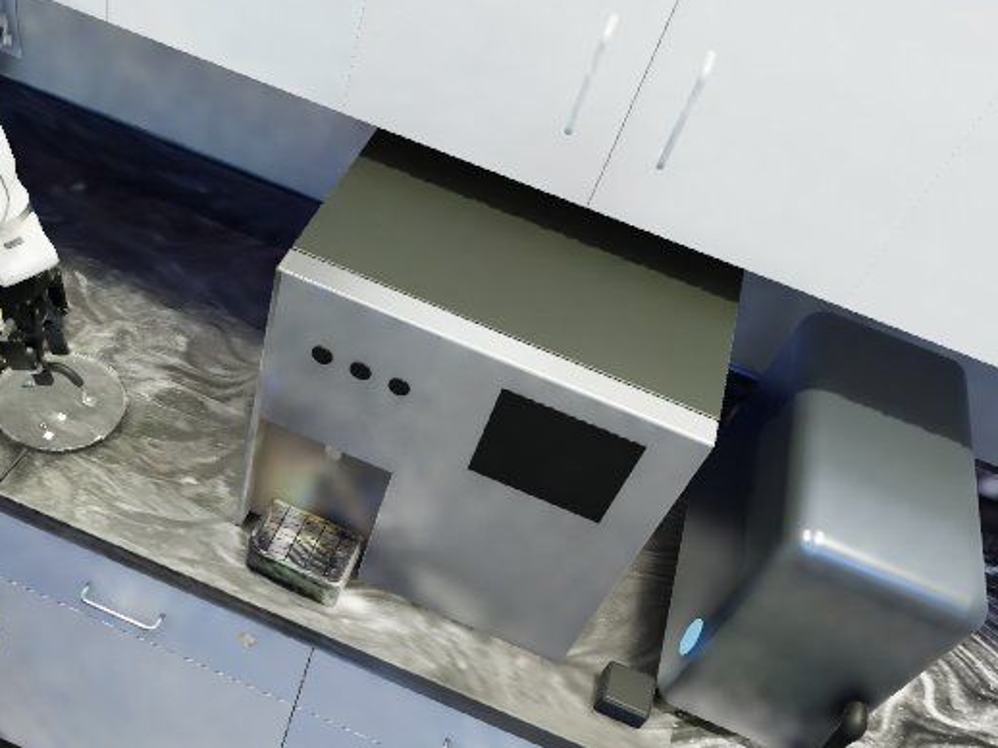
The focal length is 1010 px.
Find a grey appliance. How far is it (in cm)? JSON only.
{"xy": [854, 450], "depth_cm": 102.3}
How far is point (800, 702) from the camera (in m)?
1.076
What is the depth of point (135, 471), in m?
1.242
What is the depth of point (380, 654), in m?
1.147
